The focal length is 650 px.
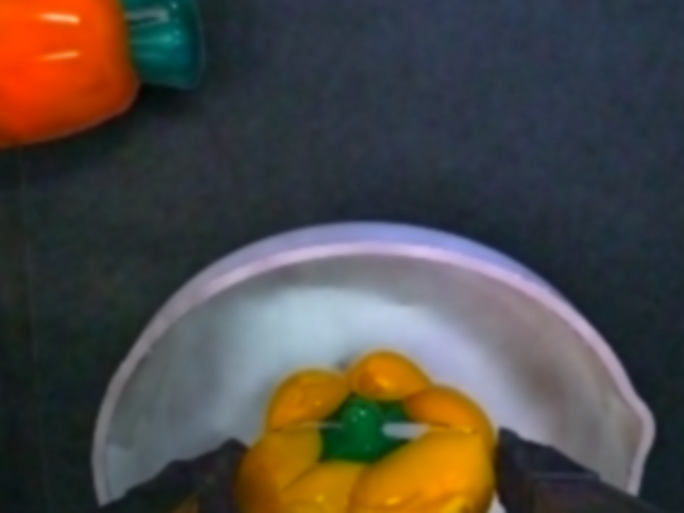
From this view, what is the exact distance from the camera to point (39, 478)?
19.4 centimetres

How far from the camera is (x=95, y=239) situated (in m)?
0.164

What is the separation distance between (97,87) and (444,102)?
0.238 ft

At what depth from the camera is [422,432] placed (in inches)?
5.18

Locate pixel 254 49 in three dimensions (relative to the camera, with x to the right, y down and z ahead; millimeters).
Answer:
(-19, -47, 144)

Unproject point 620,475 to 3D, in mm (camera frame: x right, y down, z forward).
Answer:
(62, 48, 142)

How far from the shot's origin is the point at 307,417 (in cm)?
13.9

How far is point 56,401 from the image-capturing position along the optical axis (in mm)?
182

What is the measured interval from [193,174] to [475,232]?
0.069 metres

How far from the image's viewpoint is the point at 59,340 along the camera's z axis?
17.5cm

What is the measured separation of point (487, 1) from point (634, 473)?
107 mm

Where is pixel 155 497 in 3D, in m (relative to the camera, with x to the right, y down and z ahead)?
(-0.031, 0.040, 0.115)

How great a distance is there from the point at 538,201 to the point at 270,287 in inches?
2.69

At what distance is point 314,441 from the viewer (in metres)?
0.131

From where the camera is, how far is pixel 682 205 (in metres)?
0.150

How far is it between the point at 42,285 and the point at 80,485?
62 millimetres

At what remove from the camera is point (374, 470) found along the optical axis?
0.123m
